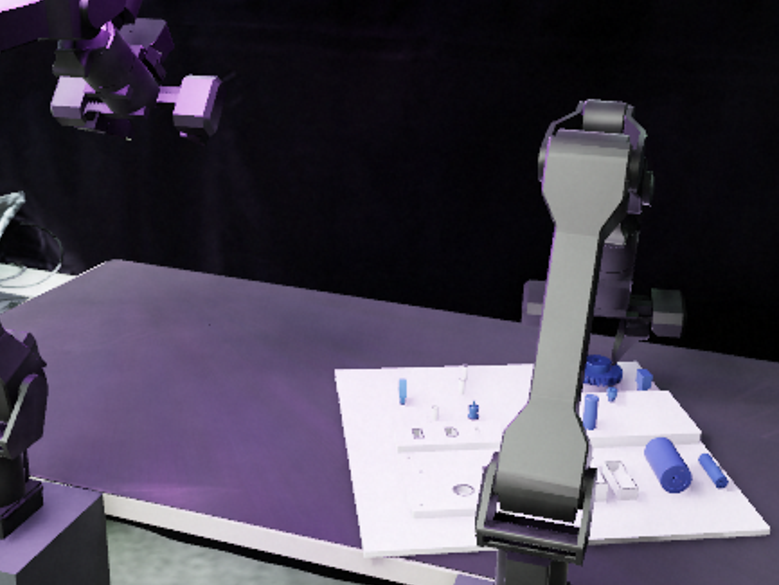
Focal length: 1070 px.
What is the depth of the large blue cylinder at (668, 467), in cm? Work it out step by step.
Actual size ≈ 6.4 cm
Edges: (652, 439), (683, 491)
Apparent size = √((683 − 652)² + (491 − 439)²) = 61 px
Distance from the camera = focal length × actual size ÷ apparent size = 1070 × 6.4 ÷ 61 = 112.3 cm
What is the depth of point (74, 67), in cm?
101.6
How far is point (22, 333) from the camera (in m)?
0.960
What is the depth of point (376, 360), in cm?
135.3
